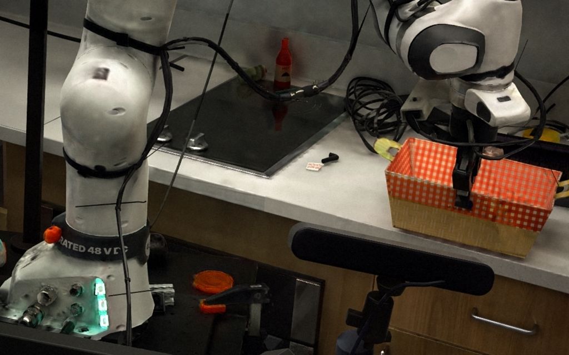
Please tell me the depth of the orange round lid at pixel column 208, row 281 as seen from the camera.
approximately 6.0 ft

Say which is more distant from the camera: the surface at column 403, row 91 or the hob knob at pixel column 201, row 145.
the surface at column 403, row 91

Please determine whether the surface at column 500, row 273 is closer to the camera than the black cable coil at pixel column 372, row 122. Reply YES or NO.
YES

Between the surface at column 30, row 321 and the surface at column 350, row 132, which is at greater depth?
the surface at column 350, row 132

From where the camera stands, is the red bottle at pixel column 284, row 66 or the surface at column 185, row 311 closer?
the surface at column 185, row 311

